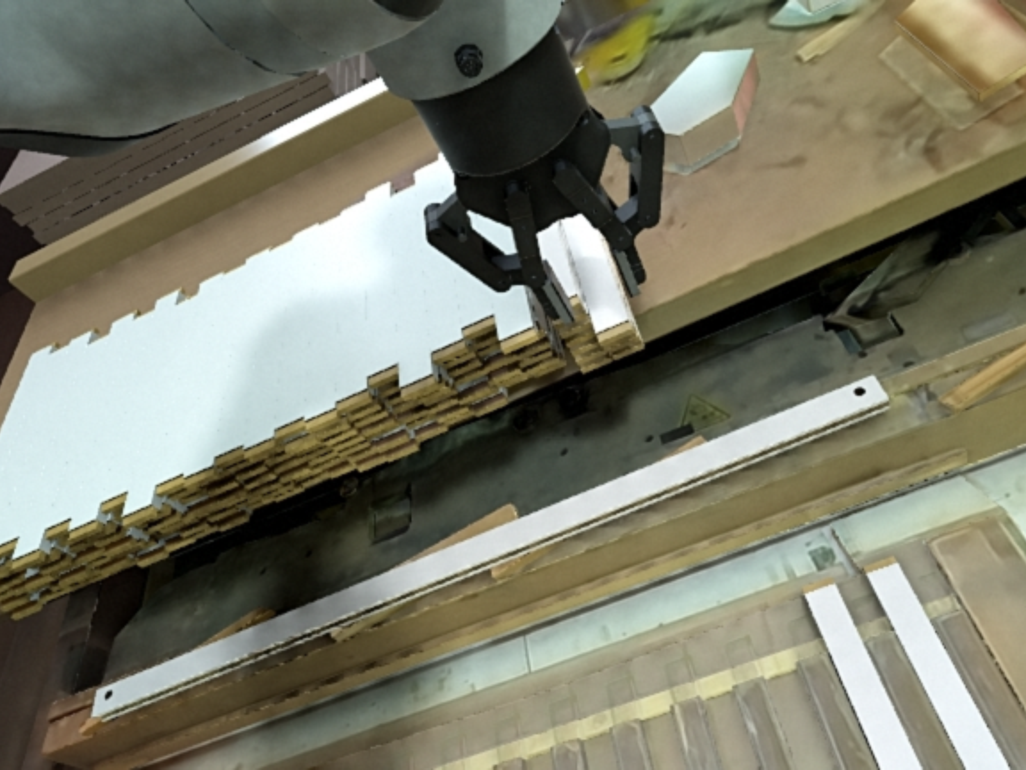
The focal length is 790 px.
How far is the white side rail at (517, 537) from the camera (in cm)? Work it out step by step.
Real size ≈ 66.5 cm
Edges: (92, 707), (883, 391)
Apparent size = sqrt((883 - 92)^2 + (707 - 391)^2) = 852 px
Distance = focal length * real size / apparent size = 790 * 66.5 / 852 = 61.7 cm
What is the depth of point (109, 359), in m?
0.687
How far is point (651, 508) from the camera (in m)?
0.591
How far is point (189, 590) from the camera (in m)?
0.779
